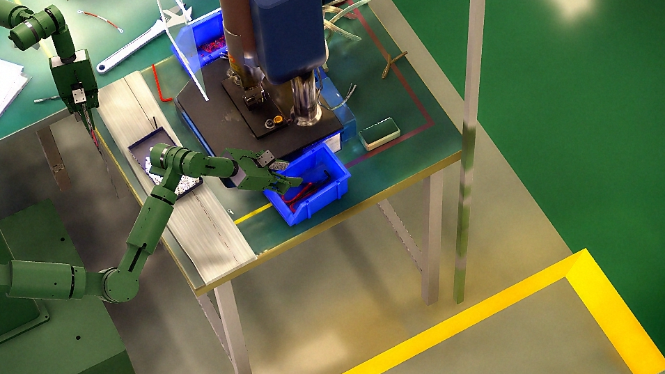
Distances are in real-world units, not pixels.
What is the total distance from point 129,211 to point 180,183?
0.983 metres

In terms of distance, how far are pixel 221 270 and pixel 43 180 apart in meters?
1.305

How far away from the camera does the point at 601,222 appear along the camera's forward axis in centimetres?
434.4

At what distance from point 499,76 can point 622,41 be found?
42.3 cm

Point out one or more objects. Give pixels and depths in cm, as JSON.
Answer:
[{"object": "transparent guard panel", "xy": [172, 24], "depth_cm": 336.0}, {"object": "black plate", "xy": [263, 111], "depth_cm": 352.1}, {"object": "silver adjustable wrench", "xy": [126, 52], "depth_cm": 373.4}, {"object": "dark purple tray", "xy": [140, 149], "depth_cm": 355.3}, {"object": "pale grey board", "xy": [224, 248], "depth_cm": 342.3}, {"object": "blue bin", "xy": [310, 204], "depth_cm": 342.9}]

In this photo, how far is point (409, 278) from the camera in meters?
4.278

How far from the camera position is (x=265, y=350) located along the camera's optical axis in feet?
13.709

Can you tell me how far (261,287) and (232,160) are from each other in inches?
45.51

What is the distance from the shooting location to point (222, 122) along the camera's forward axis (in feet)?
11.560

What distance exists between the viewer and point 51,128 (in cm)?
461.0

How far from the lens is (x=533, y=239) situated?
14.189 feet

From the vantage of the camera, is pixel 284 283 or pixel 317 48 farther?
pixel 284 283

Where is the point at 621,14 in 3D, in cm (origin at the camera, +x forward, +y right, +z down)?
(473.9, 94.3, -56.3)

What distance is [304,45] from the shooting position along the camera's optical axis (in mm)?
3244

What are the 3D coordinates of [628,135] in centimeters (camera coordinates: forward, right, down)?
(449.8, 91.7, -16.0)

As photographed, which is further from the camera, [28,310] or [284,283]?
[284,283]

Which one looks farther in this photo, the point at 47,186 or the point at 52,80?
the point at 47,186

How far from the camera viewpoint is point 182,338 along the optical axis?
165.79 inches
